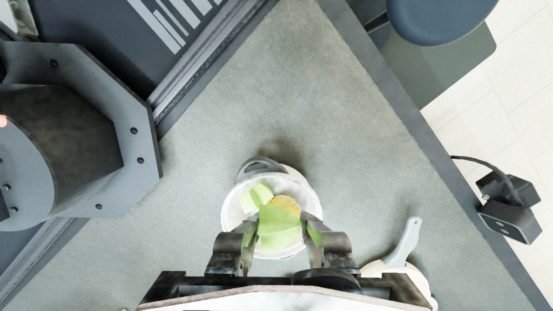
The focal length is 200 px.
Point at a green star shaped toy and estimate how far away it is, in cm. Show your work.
Location: (247, 200)
Endpoints: (242, 207), (268, 186)
Span in pixels = sqrt((268 - 242)^2 + (207 - 186)^2) = 33 px
Physical span ≈ 4.5 cm
Distance from the camera = focal length * physical span / span in pixels = 200 * 4.5 / 33 = 27.3 cm
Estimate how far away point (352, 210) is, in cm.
29.9
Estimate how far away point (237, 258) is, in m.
0.13
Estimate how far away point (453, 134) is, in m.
1.05
